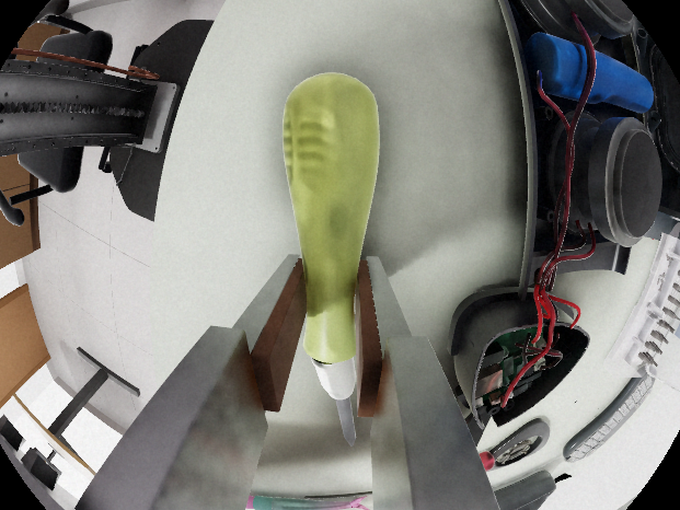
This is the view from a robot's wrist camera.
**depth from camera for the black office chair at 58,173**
Maybe 37.3 cm.

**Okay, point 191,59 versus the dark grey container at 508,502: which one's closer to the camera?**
The dark grey container at 508,502, I think.

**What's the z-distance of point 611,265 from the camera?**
Around 8.1 cm.

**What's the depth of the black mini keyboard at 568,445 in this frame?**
14.6 cm from the camera.

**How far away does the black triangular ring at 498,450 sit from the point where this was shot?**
The black triangular ring at 498,450 sits about 13.5 cm away.

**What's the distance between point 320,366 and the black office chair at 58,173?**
It comes to 80.3 cm.

